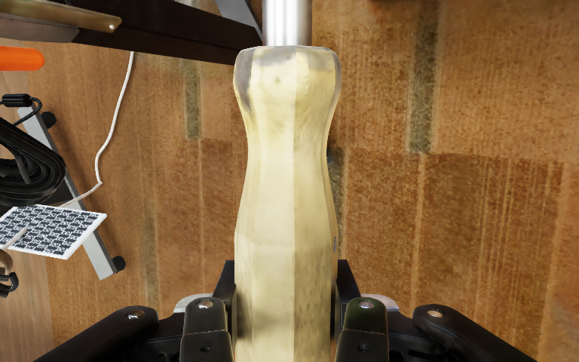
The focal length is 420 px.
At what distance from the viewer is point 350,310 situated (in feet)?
0.401

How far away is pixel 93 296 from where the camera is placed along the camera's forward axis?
142.8 centimetres

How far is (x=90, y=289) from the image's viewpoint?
142.8cm

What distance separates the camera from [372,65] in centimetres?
91.7

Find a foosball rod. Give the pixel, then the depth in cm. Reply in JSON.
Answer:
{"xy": [287, 262], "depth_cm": 12.9}

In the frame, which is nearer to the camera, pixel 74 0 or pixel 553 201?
pixel 74 0

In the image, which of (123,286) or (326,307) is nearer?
(326,307)

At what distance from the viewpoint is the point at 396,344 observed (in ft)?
0.394

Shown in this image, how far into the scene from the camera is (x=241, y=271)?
0.140 metres

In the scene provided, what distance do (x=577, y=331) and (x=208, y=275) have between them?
0.890 m

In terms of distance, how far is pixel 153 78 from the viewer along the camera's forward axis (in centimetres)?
116.6

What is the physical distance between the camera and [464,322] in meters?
0.115

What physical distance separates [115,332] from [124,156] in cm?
123.9

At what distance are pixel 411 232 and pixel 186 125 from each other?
0.651 metres

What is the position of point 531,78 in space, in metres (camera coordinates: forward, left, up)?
(0.800, -0.462, 0.195)

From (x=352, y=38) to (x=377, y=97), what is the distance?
0.143 m

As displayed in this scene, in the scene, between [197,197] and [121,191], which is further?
[121,191]

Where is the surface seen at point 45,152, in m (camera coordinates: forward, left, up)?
(0.410, 0.239, 0.028)
